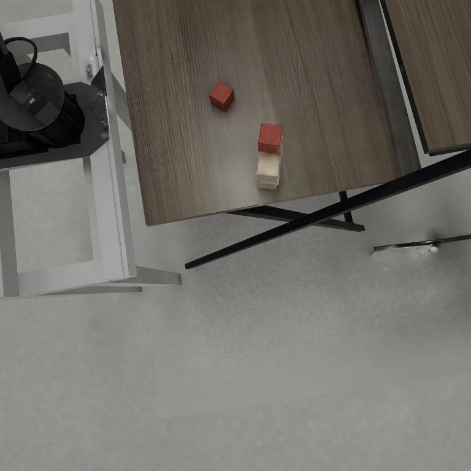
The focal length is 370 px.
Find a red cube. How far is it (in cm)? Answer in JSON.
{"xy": [265, 141], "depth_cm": 49.4}
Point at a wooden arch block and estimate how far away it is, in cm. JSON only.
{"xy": [267, 172], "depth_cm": 52.1}
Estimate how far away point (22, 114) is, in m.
0.54
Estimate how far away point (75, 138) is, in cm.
61.1
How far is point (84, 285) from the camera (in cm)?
63.3
